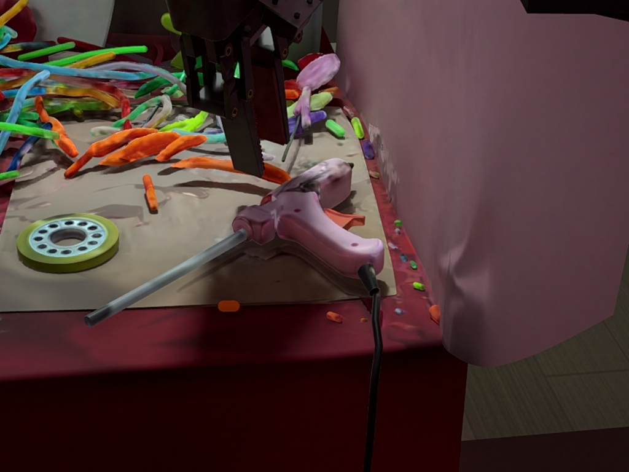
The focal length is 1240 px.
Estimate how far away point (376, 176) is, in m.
0.932
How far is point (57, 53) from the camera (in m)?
1.135
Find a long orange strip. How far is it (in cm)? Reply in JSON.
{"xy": [205, 161], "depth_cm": 90.6}
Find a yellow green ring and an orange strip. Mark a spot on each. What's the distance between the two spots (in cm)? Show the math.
Yellow green ring: pixel (39, 238), depth ≈ 82.6 cm
Orange strip: pixel (140, 145), depth ≈ 93.7 cm
Gap across the image ≈ 8.7 cm
Depth gap = 93.7 - 82.6 = 11.1 cm
Straight-line distance = √(gap across the image² + depth gap²) = √(8.7² + 11.1²) = 14.1 cm
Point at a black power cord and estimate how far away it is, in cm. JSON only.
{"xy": [369, 434], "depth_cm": 73.5}
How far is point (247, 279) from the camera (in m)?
0.795
